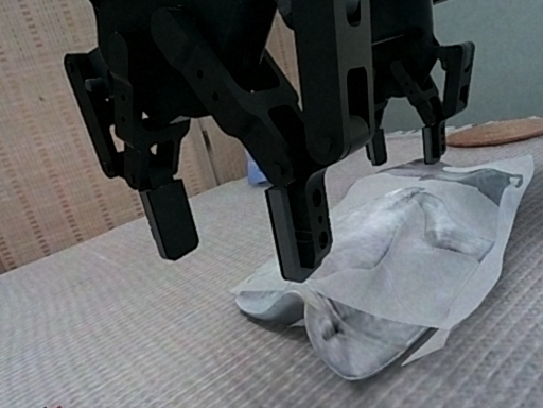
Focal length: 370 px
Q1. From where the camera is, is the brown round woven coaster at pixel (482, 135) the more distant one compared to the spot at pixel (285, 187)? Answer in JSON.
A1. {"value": true}

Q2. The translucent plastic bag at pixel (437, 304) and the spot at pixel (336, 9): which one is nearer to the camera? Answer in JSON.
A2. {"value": "spot at pixel (336, 9)"}

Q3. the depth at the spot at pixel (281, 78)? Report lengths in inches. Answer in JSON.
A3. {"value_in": 5.4}

